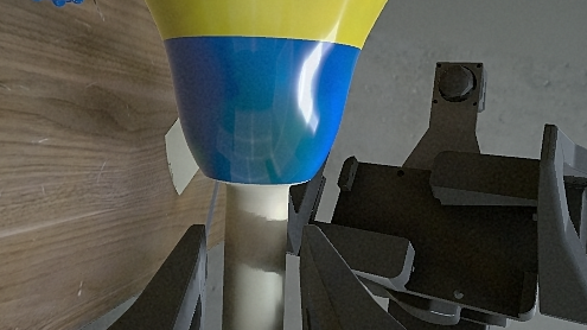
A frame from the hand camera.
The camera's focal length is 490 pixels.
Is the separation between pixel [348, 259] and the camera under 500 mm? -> Yes
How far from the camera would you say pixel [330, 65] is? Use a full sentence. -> In this image, the depth of pixel [330, 65] is roughly 89 mm.
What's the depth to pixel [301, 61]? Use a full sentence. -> From the viewpoint of this photo, pixel [301, 61] is 85 mm away.
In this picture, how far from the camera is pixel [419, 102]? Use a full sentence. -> The range from the camera to pixel [419, 102] is 897 mm.
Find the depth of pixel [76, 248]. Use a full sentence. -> Looking through the camera, pixel [76, 248] is about 392 mm away.
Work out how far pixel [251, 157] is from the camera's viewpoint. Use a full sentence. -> The distance between the lens and pixel [251, 157] is 90 mm.
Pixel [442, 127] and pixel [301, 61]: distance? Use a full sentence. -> The direct distance between pixel [442, 127] and pixel [301, 61] works out to 213 mm.
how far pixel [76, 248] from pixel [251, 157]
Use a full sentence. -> The distance from pixel [76, 248] to pixel [251, 157] is 352 mm.
